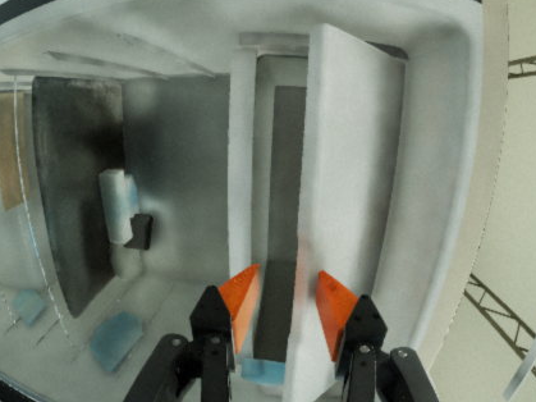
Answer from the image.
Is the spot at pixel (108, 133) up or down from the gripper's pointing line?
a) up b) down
a
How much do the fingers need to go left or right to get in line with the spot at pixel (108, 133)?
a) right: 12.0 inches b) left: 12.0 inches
b
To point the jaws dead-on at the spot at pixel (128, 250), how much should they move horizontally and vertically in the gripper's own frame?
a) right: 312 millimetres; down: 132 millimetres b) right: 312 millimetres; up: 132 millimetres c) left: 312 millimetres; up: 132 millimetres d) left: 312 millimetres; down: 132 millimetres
d
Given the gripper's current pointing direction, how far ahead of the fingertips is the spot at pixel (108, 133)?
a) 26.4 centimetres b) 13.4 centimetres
a
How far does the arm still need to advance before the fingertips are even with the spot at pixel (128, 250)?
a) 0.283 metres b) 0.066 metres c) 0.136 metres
a
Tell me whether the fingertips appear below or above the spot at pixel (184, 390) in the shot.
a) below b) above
b
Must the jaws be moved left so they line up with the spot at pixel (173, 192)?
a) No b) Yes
b
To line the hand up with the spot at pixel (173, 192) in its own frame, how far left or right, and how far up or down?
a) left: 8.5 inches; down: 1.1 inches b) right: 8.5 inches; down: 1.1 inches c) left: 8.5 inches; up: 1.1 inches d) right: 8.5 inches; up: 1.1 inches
a
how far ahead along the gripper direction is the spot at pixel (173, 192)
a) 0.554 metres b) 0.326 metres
b
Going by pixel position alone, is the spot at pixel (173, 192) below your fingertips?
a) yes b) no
b
